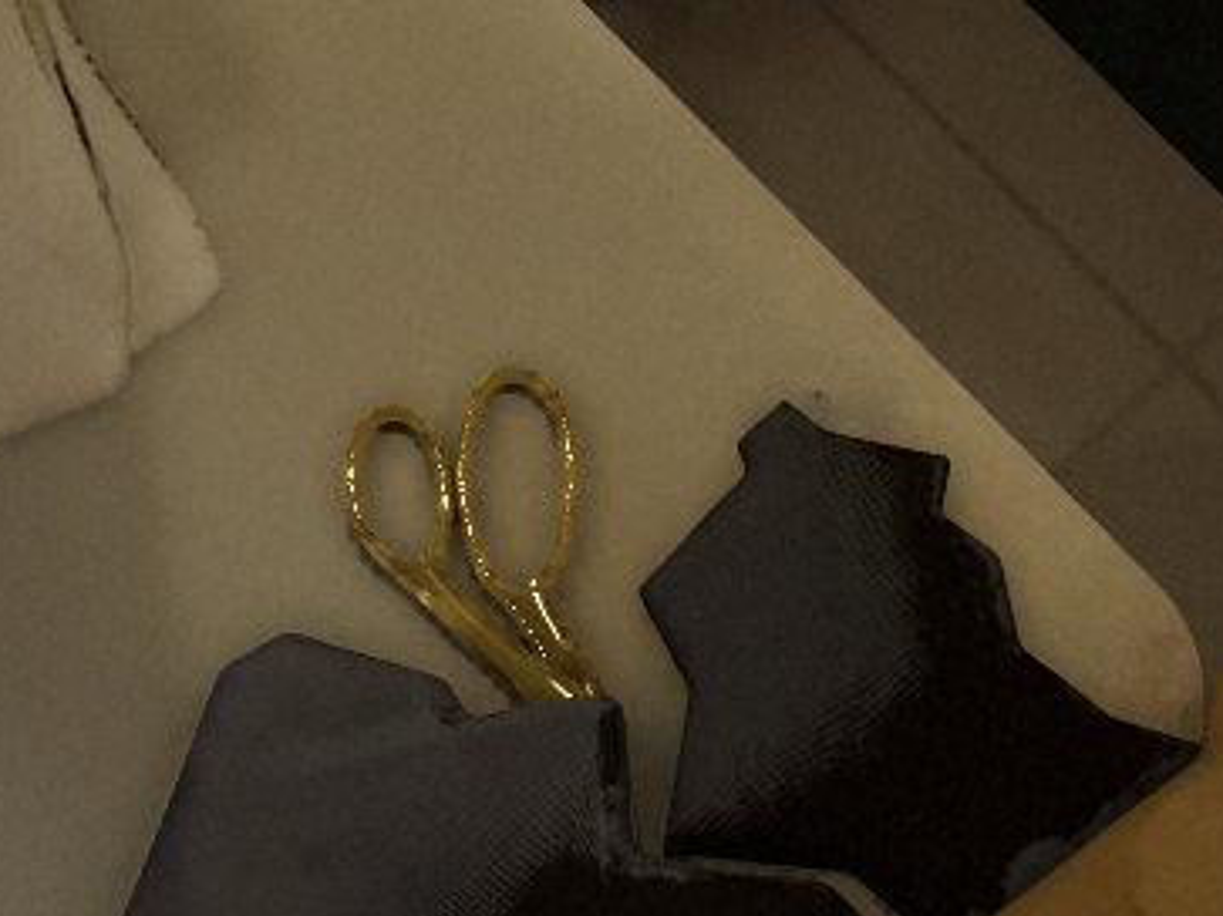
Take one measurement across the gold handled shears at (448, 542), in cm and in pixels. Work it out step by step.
True size ≈ 5.2 cm
Edges: (367, 551), (572, 529)
Size in the image = √((572 - 367)² + (551 - 529)²) = 206 px
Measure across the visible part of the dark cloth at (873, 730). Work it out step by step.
True size ≈ 12.5 cm
Edges: (694, 525), (1017, 895)
Size in the image = √((1017 - 694)² + (895 - 525)²) = 491 px
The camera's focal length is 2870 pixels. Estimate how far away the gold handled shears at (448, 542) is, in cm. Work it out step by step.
Depth = focal length × true size / size in the image = 2870 × 5.2 / 206 = 72.4 cm
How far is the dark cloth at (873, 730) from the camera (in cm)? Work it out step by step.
Depth = focal length × true size / size in the image = 2870 × 12.5 / 491 = 73.1 cm
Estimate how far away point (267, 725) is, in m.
0.712
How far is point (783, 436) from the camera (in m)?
0.739
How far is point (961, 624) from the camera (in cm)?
73.0
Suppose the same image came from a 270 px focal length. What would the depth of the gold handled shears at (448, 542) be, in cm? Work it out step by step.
Depth = focal length × true size / size in the image = 270 × 5.2 / 206 = 6.8 cm
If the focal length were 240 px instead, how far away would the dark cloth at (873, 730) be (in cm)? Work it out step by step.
Depth = focal length × true size / size in the image = 240 × 12.5 / 491 = 6.1 cm
